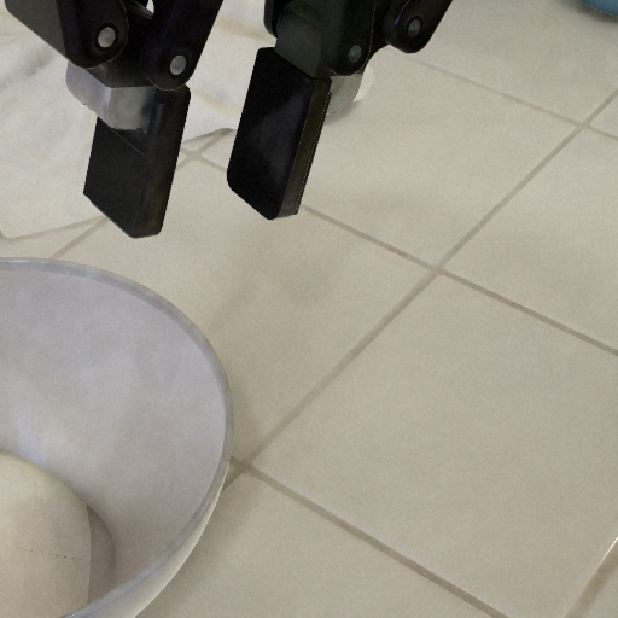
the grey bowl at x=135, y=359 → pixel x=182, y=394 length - 21 mm
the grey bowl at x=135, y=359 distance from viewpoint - 357 mm
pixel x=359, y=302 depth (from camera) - 436 mm
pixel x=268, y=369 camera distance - 411 mm
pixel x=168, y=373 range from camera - 349 mm
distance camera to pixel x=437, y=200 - 478 mm
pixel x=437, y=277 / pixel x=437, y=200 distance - 43 mm
